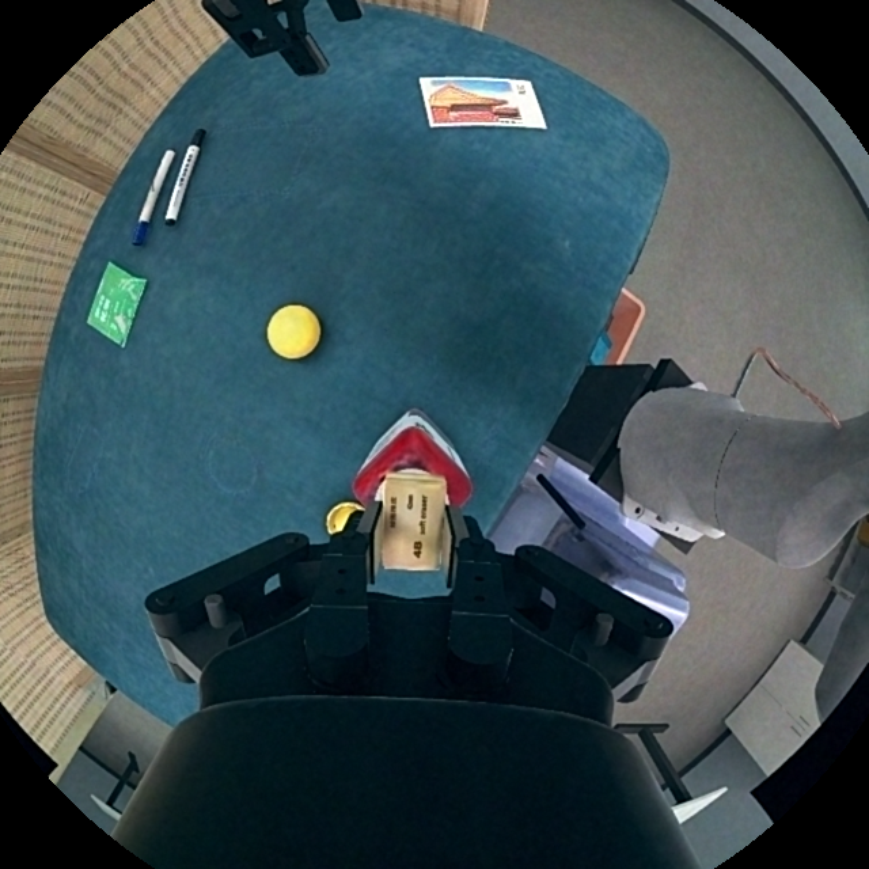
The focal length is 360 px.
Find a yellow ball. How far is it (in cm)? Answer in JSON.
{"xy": [296, 341], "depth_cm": 29.4}
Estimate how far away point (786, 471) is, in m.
0.151
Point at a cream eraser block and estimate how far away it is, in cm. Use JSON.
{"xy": [413, 539], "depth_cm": 15.2}
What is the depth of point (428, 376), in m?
0.348
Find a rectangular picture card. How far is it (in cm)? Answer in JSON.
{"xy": [494, 94], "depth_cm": 29.1}
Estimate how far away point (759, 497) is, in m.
0.170
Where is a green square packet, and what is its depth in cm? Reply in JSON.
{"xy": [117, 304], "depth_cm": 30.5}
